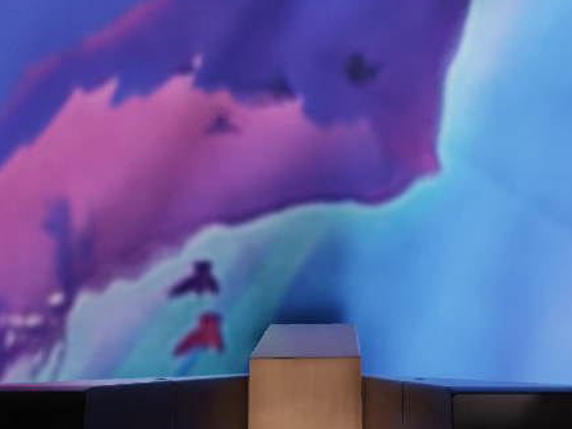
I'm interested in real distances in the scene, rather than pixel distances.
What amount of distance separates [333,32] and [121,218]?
109 mm

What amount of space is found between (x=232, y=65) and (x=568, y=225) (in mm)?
142

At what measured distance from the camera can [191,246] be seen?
0.142 metres

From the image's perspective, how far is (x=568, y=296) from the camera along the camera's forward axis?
4.80 inches

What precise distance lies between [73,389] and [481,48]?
154 millimetres

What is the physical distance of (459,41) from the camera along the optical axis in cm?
12.8

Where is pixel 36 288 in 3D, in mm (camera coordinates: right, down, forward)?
(-89, 25, 152)

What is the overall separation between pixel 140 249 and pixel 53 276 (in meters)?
0.033

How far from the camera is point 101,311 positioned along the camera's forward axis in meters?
0.148

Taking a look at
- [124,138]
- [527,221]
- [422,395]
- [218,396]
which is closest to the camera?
[422,395]

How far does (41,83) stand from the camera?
155 mm

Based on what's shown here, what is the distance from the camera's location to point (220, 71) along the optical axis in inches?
5.63

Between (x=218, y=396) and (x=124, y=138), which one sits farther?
(x=124, y=138)

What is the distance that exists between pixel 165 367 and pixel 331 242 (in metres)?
0.074

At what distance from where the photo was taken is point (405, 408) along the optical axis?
6.1cm

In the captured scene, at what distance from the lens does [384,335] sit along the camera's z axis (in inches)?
5.22

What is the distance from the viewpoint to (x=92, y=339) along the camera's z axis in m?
0.148

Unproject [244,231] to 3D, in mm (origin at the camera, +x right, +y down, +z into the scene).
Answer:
(-13, 5, 141)

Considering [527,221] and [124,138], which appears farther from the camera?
[124,138]

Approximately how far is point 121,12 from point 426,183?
0.460 ft

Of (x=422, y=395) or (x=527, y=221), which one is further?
(x=527, y=221)

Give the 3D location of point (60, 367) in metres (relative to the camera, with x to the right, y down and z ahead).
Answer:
(-0.078, 0.053, 0.150)

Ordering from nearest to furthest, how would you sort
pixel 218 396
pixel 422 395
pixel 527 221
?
pixel 422 395
pixel 218 396
pixel 527 221
